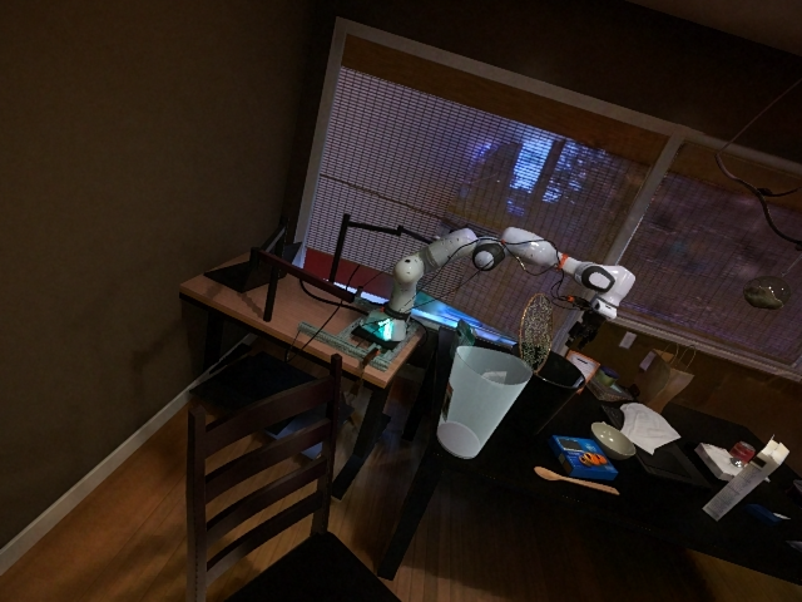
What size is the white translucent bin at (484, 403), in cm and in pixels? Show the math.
Real span ≈ 35.1 cm
Edges: (470, 457), (496, 351)
Span in the image = √((496 - 470)² + (457 - 351)²) = 109 px
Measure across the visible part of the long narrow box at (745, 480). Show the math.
Real span ≈ 34.5 cm
Edges: (711, 516), (782, 444)
Span in the image = √((782 - 711)² + (516 - 444)²) = 101 px
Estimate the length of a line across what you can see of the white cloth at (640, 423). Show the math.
Real span ≈ 25.1 cm
Edges: (621, 406), (664, 445)
Span in the image = √((664 - 621)² + (445 - 406)²) = 58 px
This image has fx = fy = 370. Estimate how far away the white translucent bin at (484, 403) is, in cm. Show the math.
Depth = focal length × real span / span in the image = 370 × 35.1 / 109 = 119.1 cm
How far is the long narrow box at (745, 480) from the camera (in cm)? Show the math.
Depth = focal length × real span / span in the image = 370 × 34.5 / 101 = 126.4 cm
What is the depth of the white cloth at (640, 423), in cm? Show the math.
Depth = focal length × real span / span in the image = 370 × 25.1 / 58 = 160.1 cm
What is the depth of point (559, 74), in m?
2.05
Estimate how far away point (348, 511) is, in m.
1.75
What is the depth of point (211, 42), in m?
1.39
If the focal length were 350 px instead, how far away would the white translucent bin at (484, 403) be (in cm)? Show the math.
Depth = focal length × real span / span in the image = 350 × 35.1 / 109 = 112.7 cm
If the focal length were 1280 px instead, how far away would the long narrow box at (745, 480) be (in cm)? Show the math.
Depth = focal length × real span / span in the image = 1280 × 34.5 / 101 = 437.2 cm
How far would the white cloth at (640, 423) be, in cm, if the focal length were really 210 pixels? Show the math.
Depth = focal length × real span / span in the image = 210 × 25.1 / 58 = 90.9 cm
